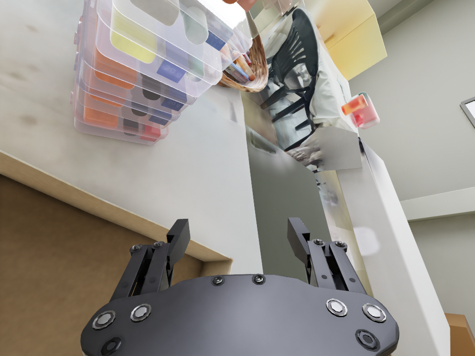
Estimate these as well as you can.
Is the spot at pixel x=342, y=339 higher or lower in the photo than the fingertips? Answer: lower
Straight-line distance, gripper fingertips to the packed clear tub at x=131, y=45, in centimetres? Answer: 16.4 cm
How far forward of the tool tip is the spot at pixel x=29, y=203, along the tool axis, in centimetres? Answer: 6.1 cm
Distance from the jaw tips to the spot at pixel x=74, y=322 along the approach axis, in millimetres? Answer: 26 mm
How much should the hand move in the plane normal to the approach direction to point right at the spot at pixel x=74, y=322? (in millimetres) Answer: left: 155 mm; down: 114 mm
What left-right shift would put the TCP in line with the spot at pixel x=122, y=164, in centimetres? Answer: left: 15.7 cm
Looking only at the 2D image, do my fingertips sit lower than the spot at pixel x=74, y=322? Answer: no
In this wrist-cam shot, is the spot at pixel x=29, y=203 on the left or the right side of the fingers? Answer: left
